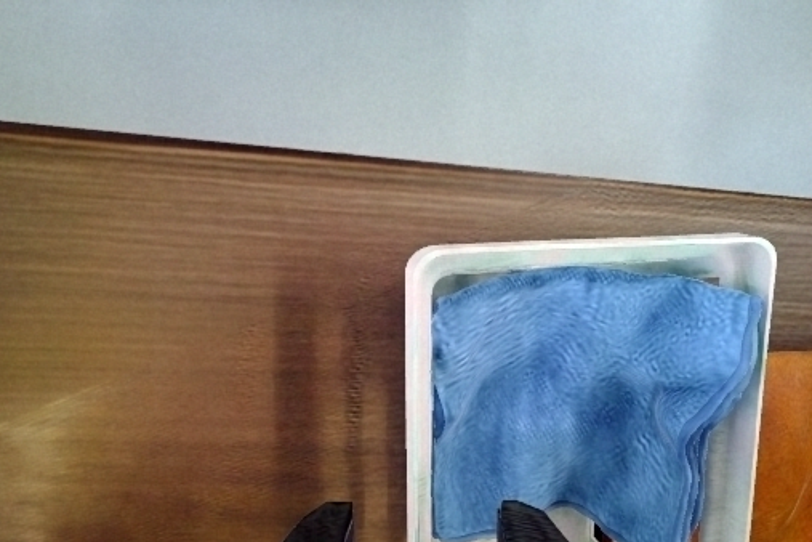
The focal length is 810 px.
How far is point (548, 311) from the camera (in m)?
0.243
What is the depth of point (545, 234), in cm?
27.0
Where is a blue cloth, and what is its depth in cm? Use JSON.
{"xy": [590, 440], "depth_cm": 26.4}
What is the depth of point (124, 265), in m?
0.244
